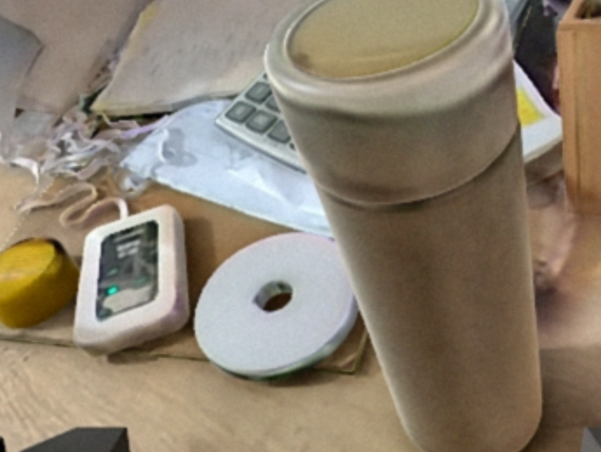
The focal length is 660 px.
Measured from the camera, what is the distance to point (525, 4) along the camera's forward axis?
1.554ft

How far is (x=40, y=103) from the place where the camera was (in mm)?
586

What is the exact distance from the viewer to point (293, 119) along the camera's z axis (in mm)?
161

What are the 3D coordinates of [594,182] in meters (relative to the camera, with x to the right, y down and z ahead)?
(0.150, -0.022, 0.326)

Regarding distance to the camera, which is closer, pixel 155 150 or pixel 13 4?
pixel 155 150

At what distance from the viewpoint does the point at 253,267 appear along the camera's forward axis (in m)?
0.37

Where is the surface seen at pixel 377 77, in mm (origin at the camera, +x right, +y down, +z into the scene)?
(17, -32, 142)

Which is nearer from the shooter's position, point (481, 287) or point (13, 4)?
point (481, 287)

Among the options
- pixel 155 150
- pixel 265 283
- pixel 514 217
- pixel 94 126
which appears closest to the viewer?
pixel 514 217

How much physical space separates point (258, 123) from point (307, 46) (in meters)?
0.29

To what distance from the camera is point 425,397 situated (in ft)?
0.77

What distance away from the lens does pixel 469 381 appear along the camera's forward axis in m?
0.22

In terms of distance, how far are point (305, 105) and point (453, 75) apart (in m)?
0.03

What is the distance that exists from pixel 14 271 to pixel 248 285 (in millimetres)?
148

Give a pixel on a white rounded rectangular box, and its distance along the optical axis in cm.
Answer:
(124, 304), 37.2 cm

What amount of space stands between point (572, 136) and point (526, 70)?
136mm

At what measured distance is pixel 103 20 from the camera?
0.63 m

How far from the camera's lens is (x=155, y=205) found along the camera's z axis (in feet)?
1.50
